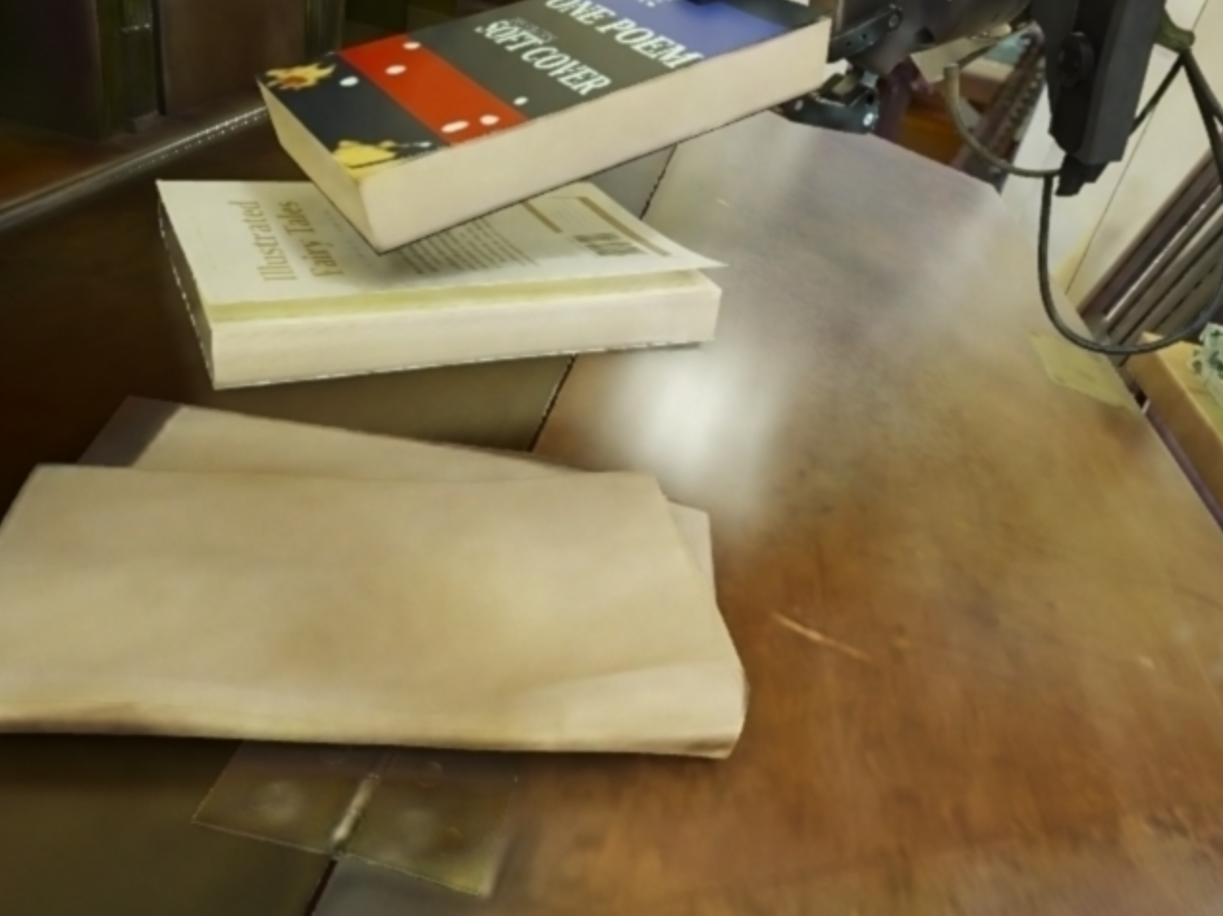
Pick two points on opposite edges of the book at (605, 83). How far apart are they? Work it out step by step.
Actual span ≈ 20.0 cm
Opposite edges: (302, 169), (831, 20)
Span in pixels = sqrt((831 - 302)^2 + (169 - 20)^2) = 550 px
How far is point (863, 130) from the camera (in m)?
0.444
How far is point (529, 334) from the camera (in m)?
0.345
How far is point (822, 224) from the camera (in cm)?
63.1
